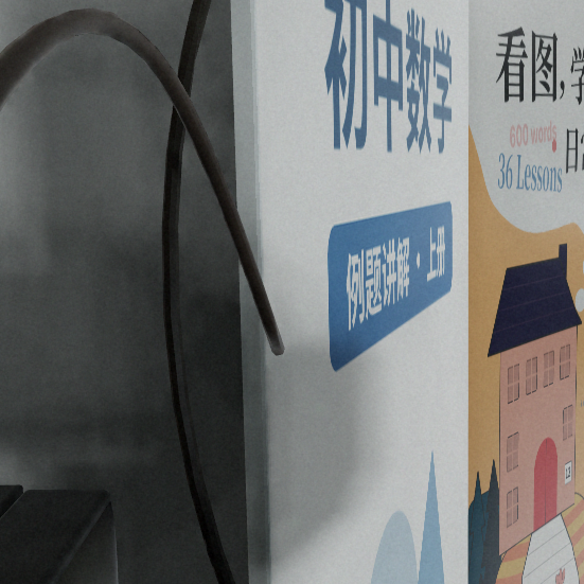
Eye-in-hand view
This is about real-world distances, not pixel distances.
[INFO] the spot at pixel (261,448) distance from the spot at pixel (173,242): 0.056 m
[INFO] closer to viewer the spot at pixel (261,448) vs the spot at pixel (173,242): the spot at pixel (173,242)
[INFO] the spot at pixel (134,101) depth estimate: 0.196 m
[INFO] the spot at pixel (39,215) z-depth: 0.180 m
